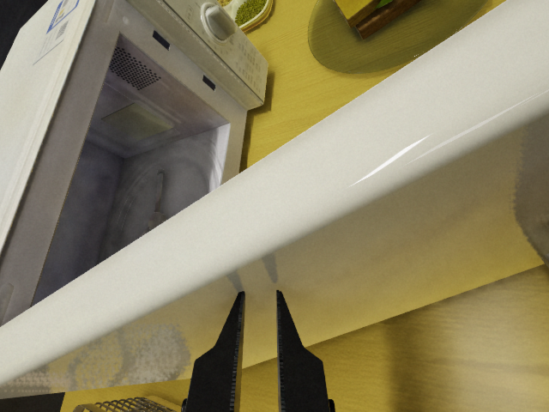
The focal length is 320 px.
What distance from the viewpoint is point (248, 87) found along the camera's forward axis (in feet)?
1.456

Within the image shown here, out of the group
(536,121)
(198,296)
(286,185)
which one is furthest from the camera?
(198,296)

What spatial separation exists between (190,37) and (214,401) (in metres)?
0.384

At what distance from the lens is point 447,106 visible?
0.082 m

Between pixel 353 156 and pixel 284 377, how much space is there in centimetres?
6.7

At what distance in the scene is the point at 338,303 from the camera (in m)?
0.185

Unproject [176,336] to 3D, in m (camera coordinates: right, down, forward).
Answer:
(-0.050, 0.066, 0.161)

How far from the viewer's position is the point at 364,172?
0.289 feet

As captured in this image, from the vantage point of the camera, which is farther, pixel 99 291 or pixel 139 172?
pixel 139 172

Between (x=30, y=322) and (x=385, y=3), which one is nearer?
(x=30, y=322)

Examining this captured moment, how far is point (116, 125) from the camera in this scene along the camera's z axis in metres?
0.490

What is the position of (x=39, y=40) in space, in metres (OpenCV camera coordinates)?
(-0.271, -0.191, 0.363)

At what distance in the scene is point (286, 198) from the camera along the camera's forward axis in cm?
9.9

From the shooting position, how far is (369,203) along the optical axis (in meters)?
0.091

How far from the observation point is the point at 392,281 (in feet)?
0.561

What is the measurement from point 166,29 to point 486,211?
374 millimetres

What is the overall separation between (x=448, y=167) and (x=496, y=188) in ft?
0.101
